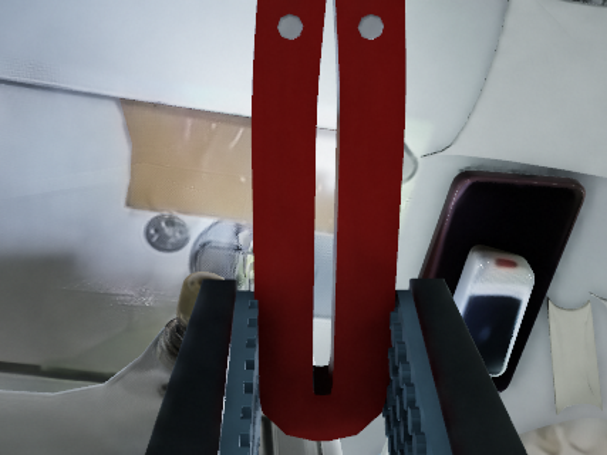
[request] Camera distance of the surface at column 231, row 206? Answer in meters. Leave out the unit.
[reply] 0.426
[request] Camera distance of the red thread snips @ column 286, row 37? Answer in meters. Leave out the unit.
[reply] 0.093
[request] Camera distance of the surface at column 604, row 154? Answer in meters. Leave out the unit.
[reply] 0.429
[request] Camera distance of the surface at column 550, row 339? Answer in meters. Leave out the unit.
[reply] 0.496
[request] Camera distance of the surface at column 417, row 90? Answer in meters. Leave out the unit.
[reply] 0.402
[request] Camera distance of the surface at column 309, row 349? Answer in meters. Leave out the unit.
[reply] 0.110
